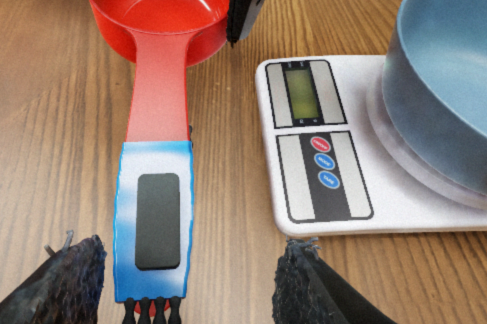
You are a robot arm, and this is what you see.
Query: How far does the hand have to reach forward to get level with the red scoop at (180,13)? Give it in centimeters.
Result: 11.7 centimetres
Query: How far does the hand have to reach forward to get level with point (298,33)? Give it in centimeters.
Result: 30.1 centimetres
Query: How far does the hand have to reach forward to get level with point (193,62)? Give it in centimeters.
Result: 8.0 centimetres
Query: Relative to the gripper, how far over to the left or right is the red scoop at (180,13)? Give it in centimeters.
Result: left 0.7 centimetres
Query: I need to center on point (298,33). Shift left or right?
Result: right
